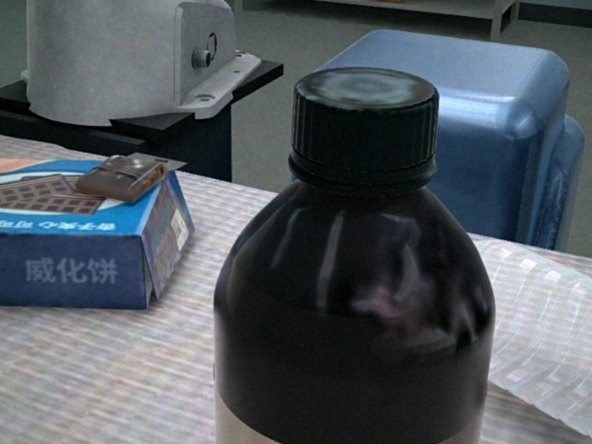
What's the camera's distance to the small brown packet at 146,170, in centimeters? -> 48.6 centimeters
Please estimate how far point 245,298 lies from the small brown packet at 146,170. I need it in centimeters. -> 30.8 centimeters
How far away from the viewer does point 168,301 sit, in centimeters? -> 46.9 centimeters
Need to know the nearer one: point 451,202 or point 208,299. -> point 208,299
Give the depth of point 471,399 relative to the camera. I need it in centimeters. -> 19.5 centimeters
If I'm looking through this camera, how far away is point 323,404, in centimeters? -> 18.2 centimeters
